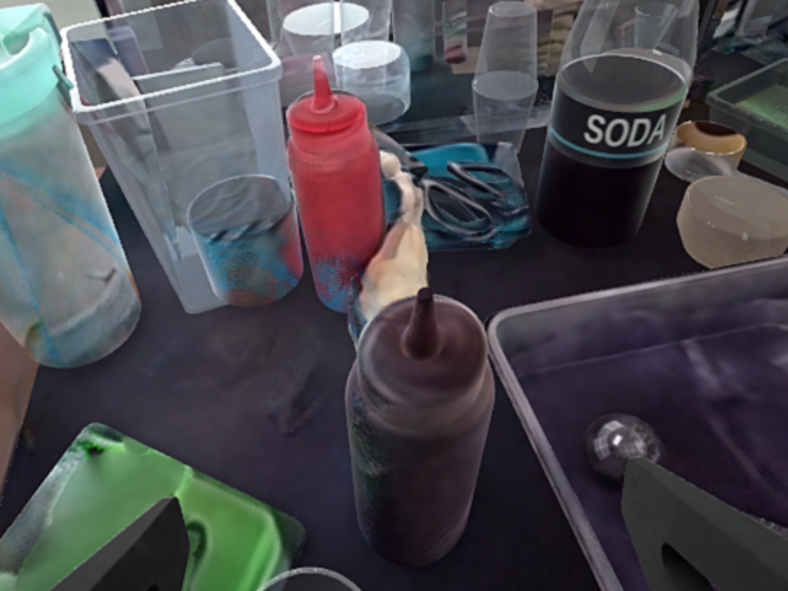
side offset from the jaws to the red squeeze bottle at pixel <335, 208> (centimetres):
left by 3
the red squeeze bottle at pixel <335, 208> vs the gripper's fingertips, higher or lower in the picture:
higher
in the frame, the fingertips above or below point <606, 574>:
above
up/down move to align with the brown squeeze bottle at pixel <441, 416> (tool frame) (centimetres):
down by 5
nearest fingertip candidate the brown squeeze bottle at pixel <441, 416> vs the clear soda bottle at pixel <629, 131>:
brown squeeze bottle
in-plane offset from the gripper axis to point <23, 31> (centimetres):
left by 21; up by 9
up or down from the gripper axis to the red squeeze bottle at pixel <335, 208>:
down
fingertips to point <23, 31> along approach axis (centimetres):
27
